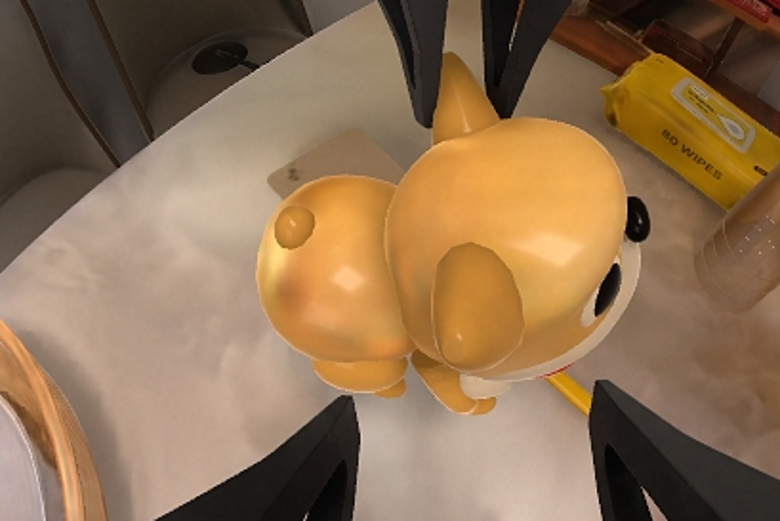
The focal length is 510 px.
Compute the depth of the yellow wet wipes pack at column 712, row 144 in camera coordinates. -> around 17.3 inches
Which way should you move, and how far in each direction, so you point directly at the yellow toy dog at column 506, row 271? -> 0.4 inches to the right; 0.5 inches up
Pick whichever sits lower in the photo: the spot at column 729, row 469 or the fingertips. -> the spot at column 729, row 469
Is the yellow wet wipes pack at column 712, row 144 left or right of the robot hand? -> right
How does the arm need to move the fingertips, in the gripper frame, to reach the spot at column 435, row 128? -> 0.5 inches to the left; 1.7 inches up; 3.8 inches forward
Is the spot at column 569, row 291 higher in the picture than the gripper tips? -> yes
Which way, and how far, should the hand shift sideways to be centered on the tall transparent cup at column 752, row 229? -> 8.8 inches to the right
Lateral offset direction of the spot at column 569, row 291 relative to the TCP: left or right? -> right
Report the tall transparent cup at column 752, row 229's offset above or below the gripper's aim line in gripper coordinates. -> 2.2 inches down
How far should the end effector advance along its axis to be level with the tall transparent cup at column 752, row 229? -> around 9.3 inches
